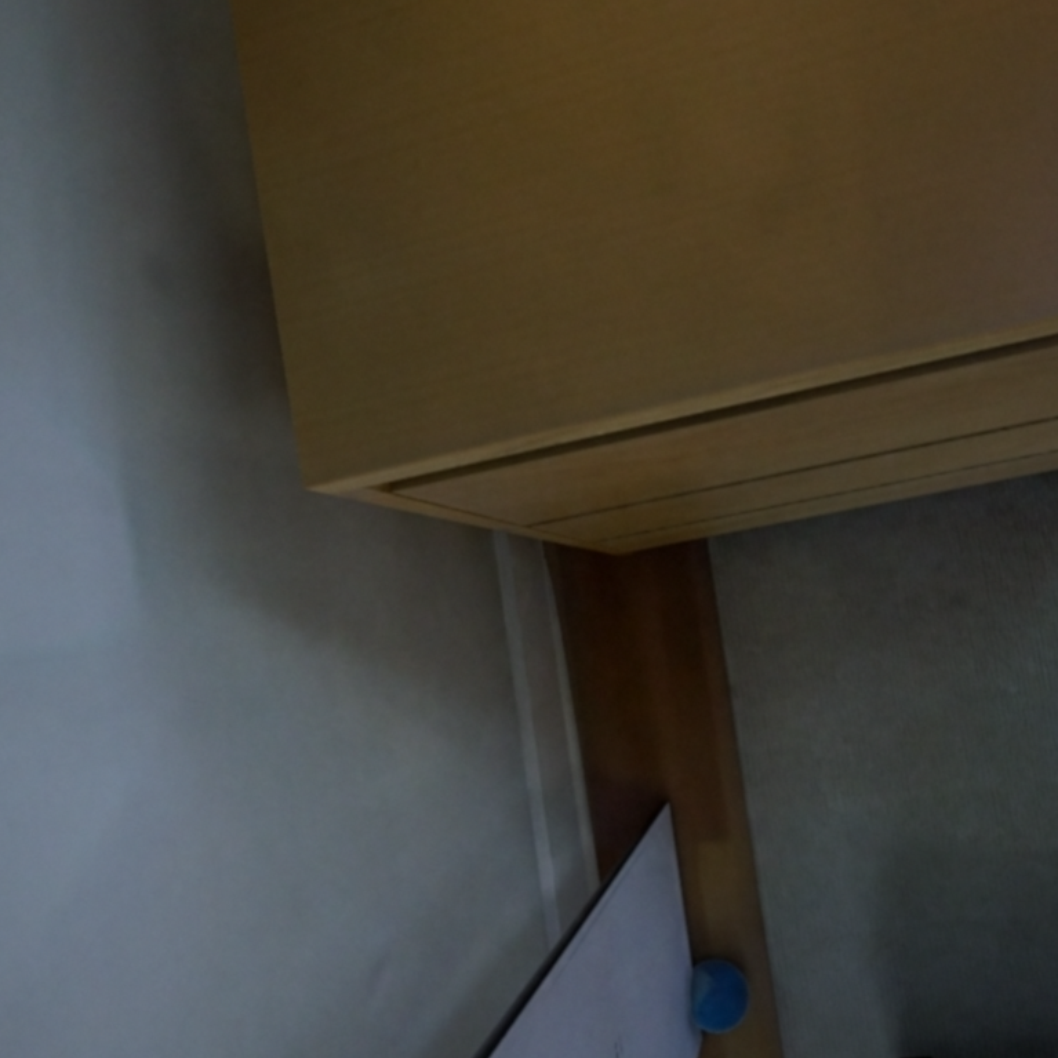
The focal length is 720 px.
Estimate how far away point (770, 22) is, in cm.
29.8
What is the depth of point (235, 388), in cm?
47.5
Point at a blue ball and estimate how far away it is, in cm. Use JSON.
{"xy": [712, 989], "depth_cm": 98.3}
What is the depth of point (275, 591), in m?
0.48
